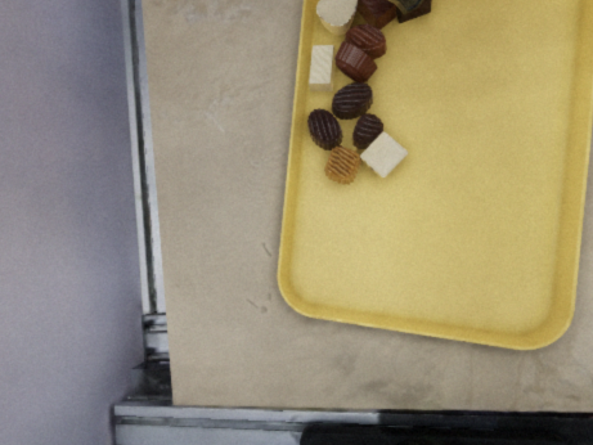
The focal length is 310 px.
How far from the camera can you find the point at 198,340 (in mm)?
294

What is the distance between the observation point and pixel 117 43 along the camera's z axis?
36.8cm

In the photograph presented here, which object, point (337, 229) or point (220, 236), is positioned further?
point (220, 236)

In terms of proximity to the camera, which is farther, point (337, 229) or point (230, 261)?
point (230, 261)

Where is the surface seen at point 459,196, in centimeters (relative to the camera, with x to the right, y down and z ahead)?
(13.2, -2.1, 25.1)

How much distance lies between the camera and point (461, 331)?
241 millimetres

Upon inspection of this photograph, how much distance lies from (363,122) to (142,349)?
13.59 inches

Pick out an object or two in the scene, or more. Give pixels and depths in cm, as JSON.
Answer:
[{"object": "white chocolate", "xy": [326, 62], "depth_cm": 26.3}, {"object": "light brown chocolate", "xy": [344, 158], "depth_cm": 25.2}, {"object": "small brown chocolate", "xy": [362, 62], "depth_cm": 25.0}]

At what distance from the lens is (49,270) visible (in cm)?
25.7

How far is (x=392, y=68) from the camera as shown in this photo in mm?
266

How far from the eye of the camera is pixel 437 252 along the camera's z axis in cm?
25.2

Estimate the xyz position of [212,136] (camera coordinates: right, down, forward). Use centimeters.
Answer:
(-8.2, -8.4, 30.0)

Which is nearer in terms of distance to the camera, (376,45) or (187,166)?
(376,45)

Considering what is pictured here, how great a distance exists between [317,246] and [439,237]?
101 mm

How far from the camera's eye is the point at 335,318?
25.4 cm

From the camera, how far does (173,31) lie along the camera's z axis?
0.313m

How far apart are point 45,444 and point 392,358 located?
293mm

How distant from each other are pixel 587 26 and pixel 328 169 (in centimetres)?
21.4
